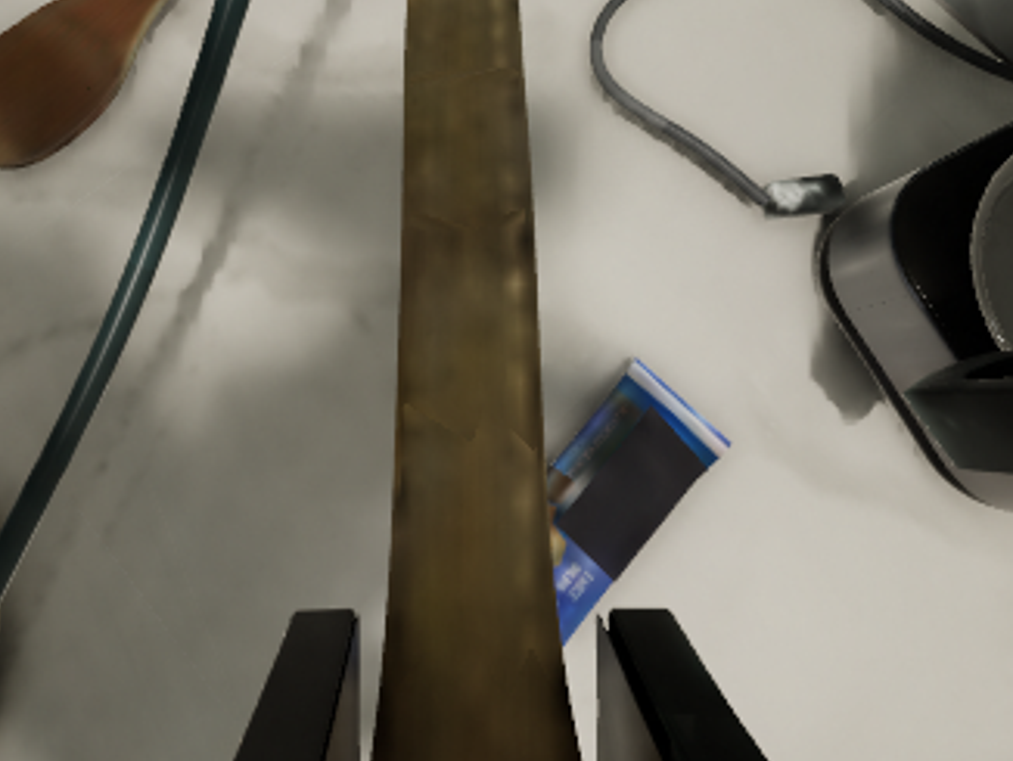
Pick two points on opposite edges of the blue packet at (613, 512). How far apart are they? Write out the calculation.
Physical size: about 4.4 cm
Opposite edges: (553, 462), (646, 540)
Size in the image = sqrt((646 - 553)^2 + (540 - 462)^2) = 121 px
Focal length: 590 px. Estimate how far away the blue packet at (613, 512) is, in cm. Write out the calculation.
Distance from the camera = focal length * physical size / size in the image = 590 * 4.4 / 121 = 21.5 cm
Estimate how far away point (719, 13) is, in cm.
28.7
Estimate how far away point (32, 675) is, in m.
0.210
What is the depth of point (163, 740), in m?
0.208
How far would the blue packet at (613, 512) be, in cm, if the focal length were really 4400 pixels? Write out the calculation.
Distance from the camera = focal length * physical size / size in the image = 4400 * 4.4 / 121 = 160.0 cm
